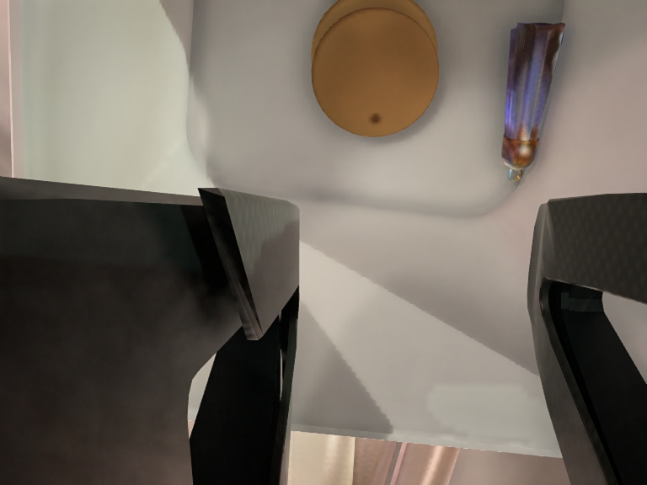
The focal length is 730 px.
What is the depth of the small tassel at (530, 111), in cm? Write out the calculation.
Physical size ~ 3.0 cm
Opposite edges: (526, 168), (538, 22)
Apparent size = sqrt((538 - 526)**2 + (168 - 22)**2) = 146 px
Depth = focal length * physical size / apparent size = 730 * 3.0 / 146 = 15.0 cm
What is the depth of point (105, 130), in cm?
11.1
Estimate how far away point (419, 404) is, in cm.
10.7
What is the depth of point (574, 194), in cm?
14.2
